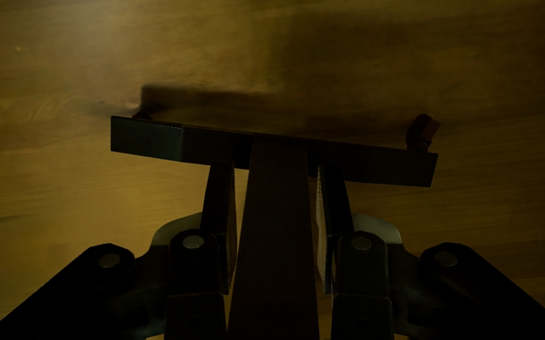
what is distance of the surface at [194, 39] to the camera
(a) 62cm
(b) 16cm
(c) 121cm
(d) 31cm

c

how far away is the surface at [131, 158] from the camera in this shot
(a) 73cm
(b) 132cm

b

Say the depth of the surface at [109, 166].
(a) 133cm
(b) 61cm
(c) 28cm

a

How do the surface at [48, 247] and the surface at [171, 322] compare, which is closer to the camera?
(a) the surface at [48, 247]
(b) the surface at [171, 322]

b

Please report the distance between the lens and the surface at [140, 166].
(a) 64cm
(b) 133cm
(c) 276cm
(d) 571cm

b

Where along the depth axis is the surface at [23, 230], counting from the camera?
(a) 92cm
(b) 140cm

b

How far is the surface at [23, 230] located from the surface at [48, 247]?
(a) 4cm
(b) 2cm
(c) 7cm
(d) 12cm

c

